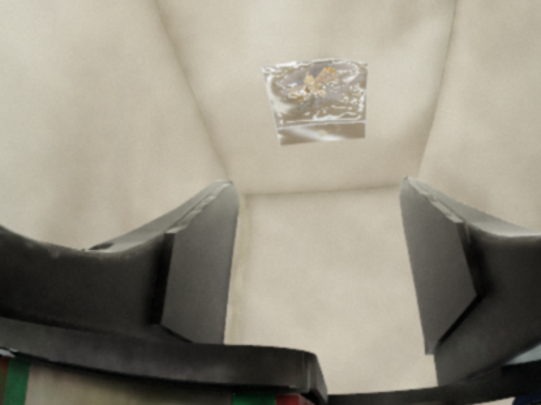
For the next grasp on pixel (437,89), shift left or shift right?
Answer: right
Determine the left-right offset of pixel (111,173) from the fingertips. Report lengths in inches. Round it. Just the number. Count right as positive.
Answer: -4
On which side, left or right, of the fingers is pixel (197,51)?
Answer: left
Is the small clear plastic packet seen at (305,91) at a distance of less than 6 in from the tips of the gripper fingers? Return a boolean.
Answer: true
How far must you still advance to be level with pixel (437,89), in inches? Round it. Just the number.
Answer: 3
How far from the camera would you say pixel (197,51) is, in inches? Round it. Just the number.
Answer: 7
